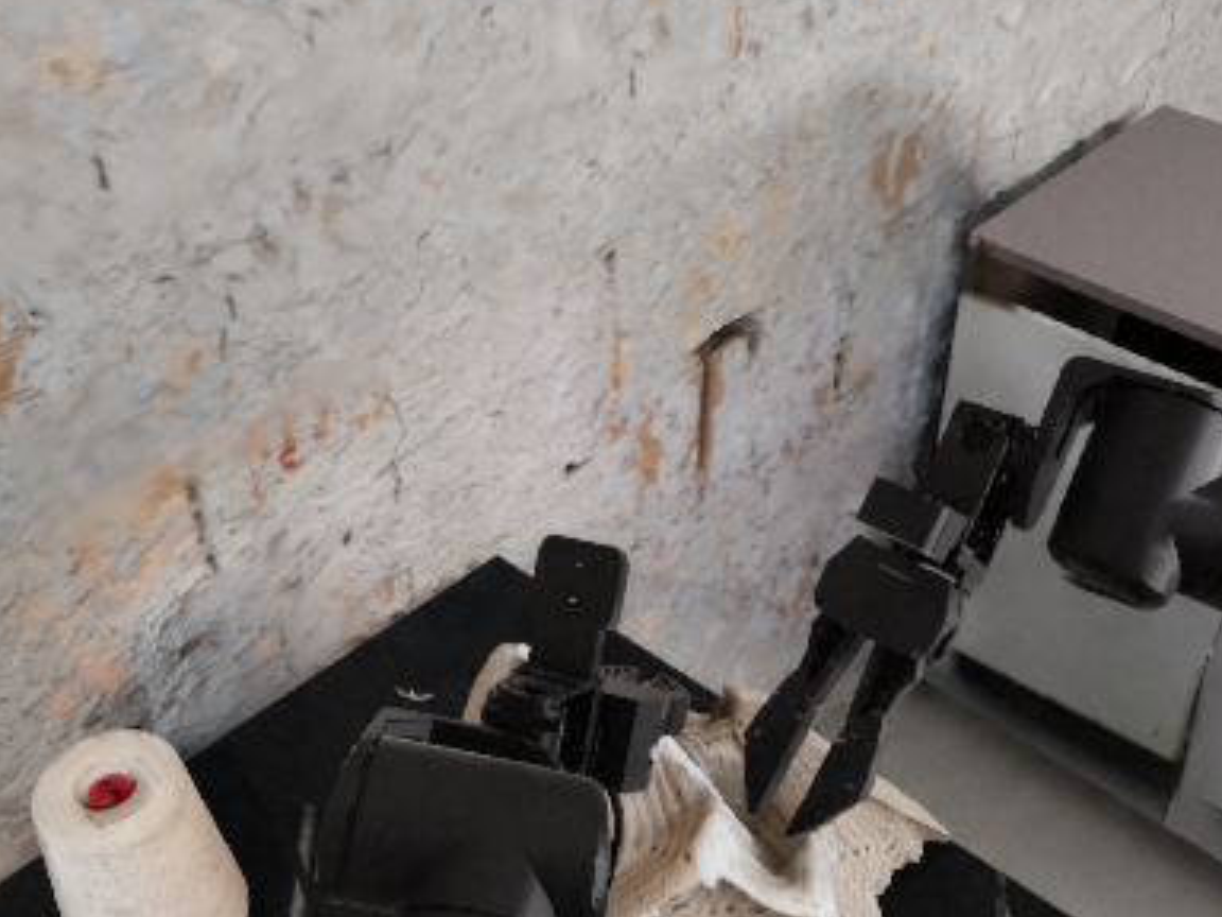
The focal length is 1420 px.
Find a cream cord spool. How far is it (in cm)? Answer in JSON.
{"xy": [170, 877], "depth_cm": 93.0}
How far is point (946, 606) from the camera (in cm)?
84.5
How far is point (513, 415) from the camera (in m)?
1.28
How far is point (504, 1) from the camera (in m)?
1.06
